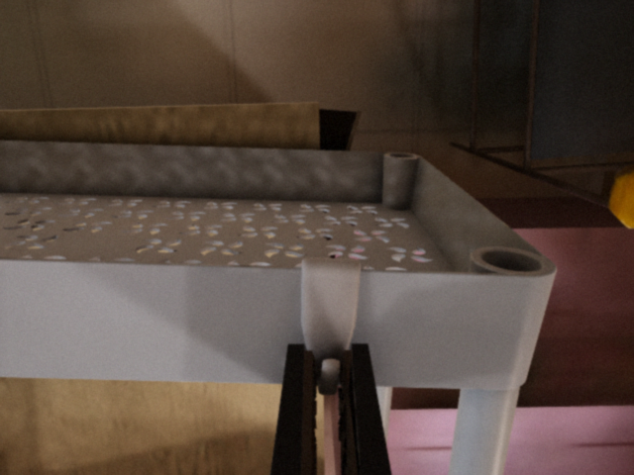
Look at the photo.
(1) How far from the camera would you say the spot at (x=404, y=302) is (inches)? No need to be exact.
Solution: 5
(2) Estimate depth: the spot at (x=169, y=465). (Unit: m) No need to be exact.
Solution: 0.39
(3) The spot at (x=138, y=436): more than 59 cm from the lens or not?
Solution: no
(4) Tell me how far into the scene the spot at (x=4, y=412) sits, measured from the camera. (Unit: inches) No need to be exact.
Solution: 15
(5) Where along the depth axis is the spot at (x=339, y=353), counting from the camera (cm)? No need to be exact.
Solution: 13
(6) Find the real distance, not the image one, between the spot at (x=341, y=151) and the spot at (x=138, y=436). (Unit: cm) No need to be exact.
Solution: 27
